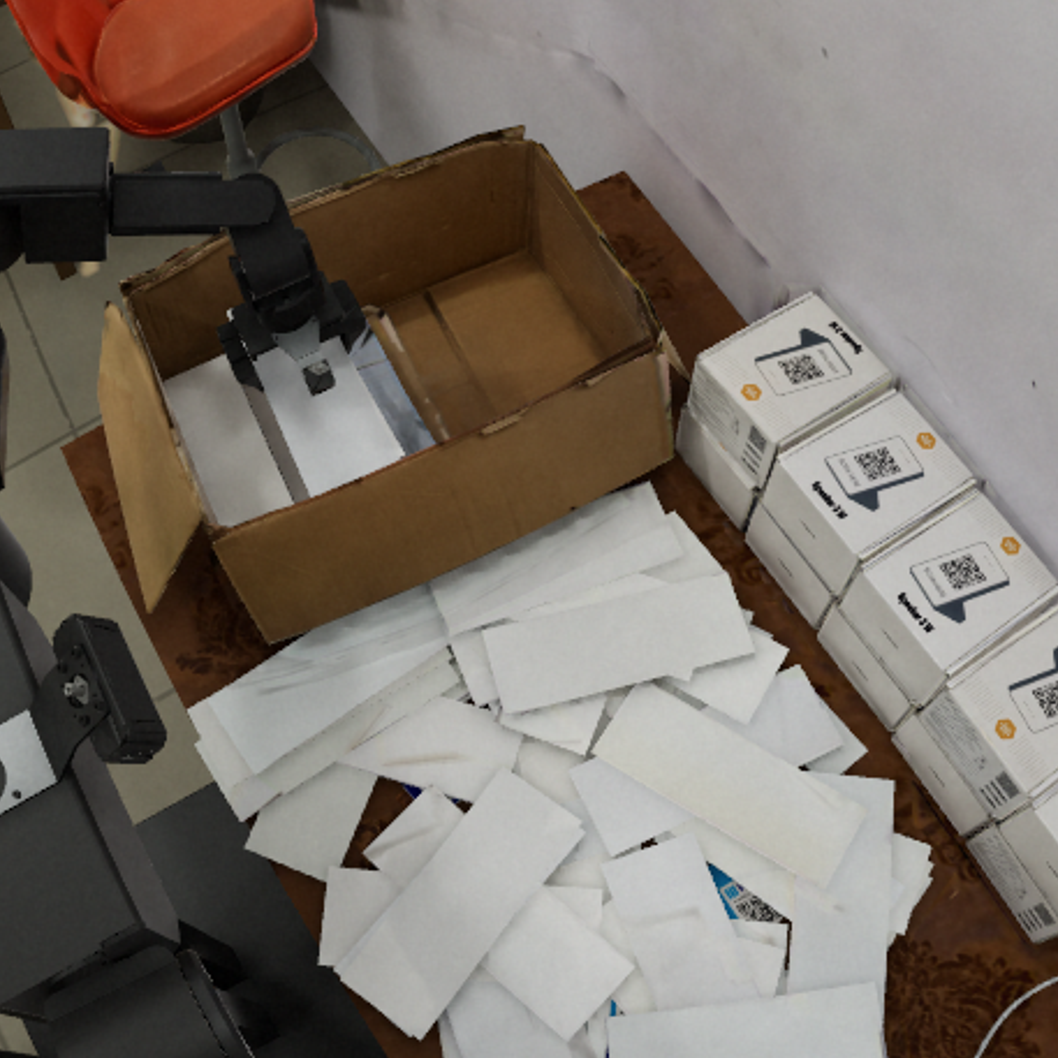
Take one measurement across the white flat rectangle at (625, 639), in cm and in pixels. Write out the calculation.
True span ~ 26.3 cm
Opposite edges: (493, 673), (740, 611)
Span in the image = sqrt((740 - 493)**2 + (673 - 611)**2) = 255 px
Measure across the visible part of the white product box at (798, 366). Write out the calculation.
True span ~ 18.2 cm
Opposite edges: (715, 435), (848, 326)
Span in the image = sqrt((848 - 715)**2 + (435 - 326)**2) = 172 px
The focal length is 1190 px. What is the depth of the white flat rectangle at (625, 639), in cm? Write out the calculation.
Distance from the camera = focal length * true span / span in the image = 1190 * 26.3 / 255 = 122.7 cm
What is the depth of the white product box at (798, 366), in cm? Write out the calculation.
Distance from the camera = focal length * true span / span in the image = 1190 * 18.2 / 172 = 125.9 cm
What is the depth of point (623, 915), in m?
1.10
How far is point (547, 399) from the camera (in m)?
1.13
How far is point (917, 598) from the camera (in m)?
1.10
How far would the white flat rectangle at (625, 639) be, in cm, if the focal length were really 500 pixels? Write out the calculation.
Distance from the camera = focal length * true span / span in the image = 500 * 26.3 / 255 = 51.6 cm
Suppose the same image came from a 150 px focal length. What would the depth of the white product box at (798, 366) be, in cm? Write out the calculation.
Distance from the camera = focal length * true span / span in the image = 150 * 18.2 / 172 = 15.9 cm
